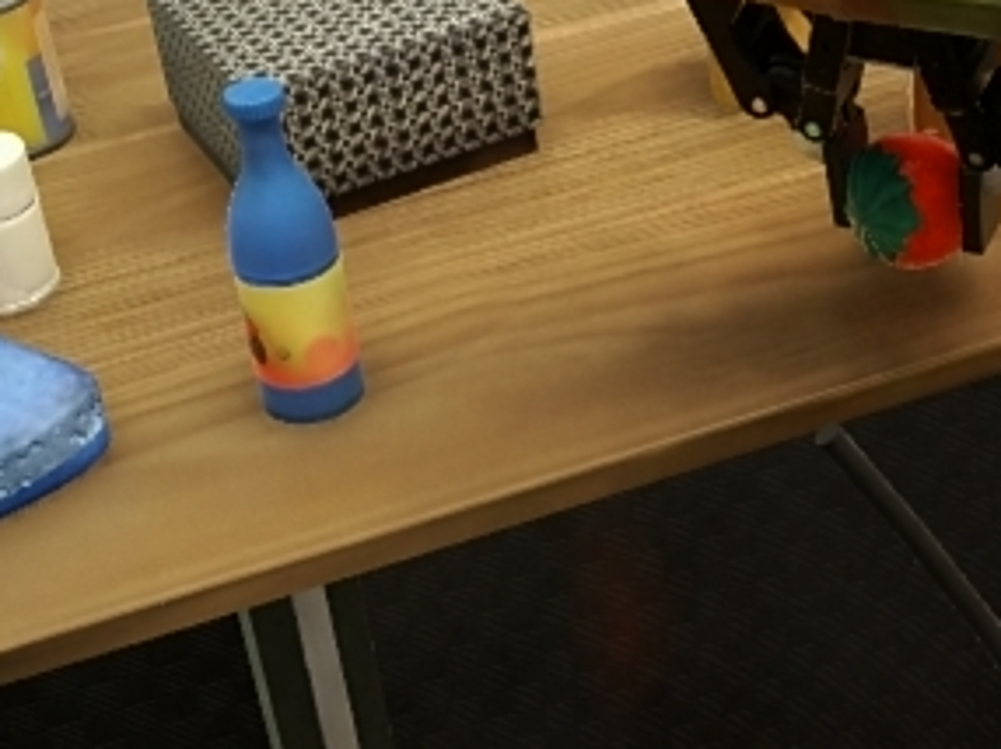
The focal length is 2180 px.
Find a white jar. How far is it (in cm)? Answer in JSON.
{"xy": [1, 257], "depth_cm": 73.2}
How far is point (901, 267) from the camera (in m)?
0.731
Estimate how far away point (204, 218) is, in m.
0.791
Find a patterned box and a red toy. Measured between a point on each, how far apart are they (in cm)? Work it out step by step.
Patterned box: pixel (386, 19), depth ≈ 78.3 cm
Red toy: pixel (908, 166), depth ≈ 68.9 cm
Gap across the image ≈ 18.9 cm
Depth gap = 78.3 - 68.9 = 9.4 cm
Straight-line distance = sqrt(gap across the image^2 + depth gap^2) = sqrt(18.9^2 + 9.4^2) = 21.1 cm
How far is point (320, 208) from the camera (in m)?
0.650
